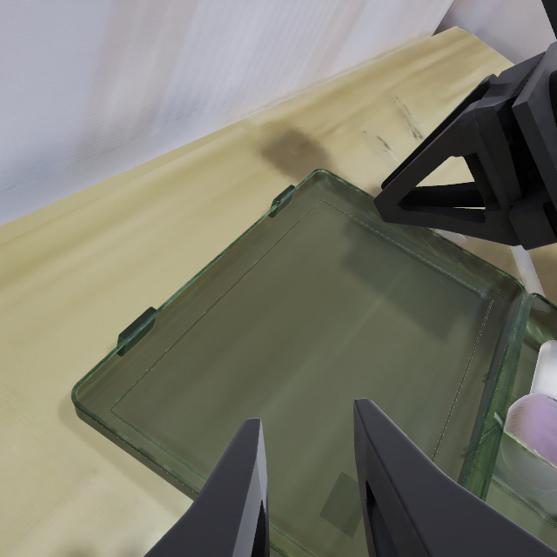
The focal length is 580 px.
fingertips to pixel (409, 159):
22.7 centimeters
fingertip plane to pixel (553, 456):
9.3 centimeters
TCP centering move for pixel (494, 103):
right 9.0 centimeters / up 2.9 centimeters
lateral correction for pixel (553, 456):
right
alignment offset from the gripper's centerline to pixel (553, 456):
right 11.2 centimeters / down 10.2 centimeters
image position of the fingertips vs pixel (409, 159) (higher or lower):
lower
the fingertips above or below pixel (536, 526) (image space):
above
